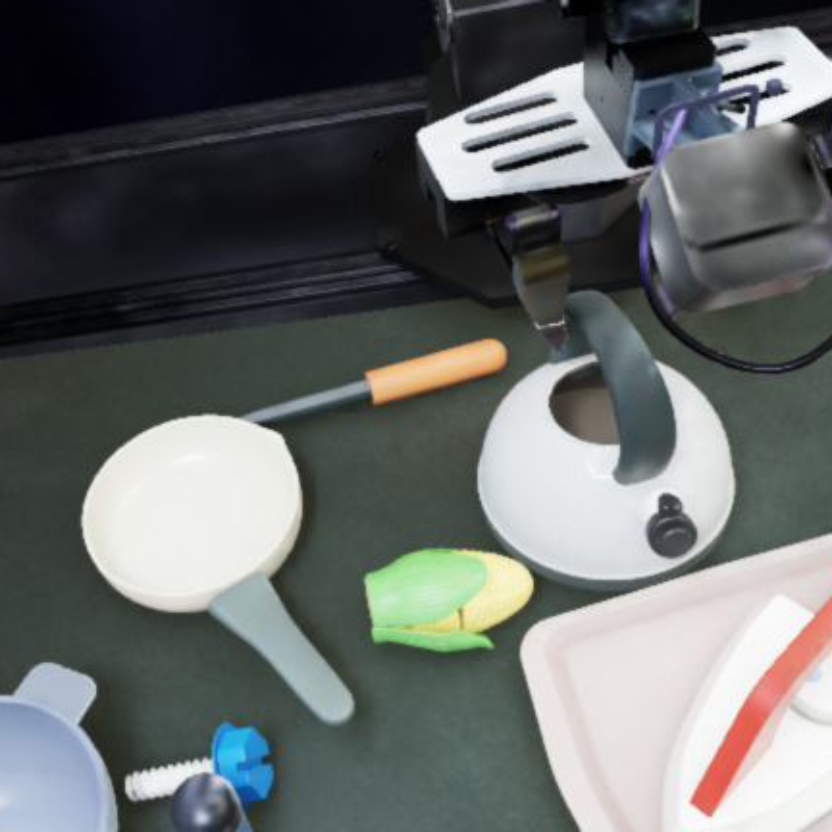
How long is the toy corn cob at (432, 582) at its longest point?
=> Approx. 76 millimeters
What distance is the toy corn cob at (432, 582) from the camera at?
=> Approx. 552 millimeters
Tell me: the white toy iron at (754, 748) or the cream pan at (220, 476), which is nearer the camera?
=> The white toy iron
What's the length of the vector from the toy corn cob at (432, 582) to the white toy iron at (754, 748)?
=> Approx. 152 millimeters
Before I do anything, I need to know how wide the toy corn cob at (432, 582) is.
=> Approx. 47 millimeters
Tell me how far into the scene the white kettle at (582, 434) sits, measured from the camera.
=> Approx. 628 millimeters
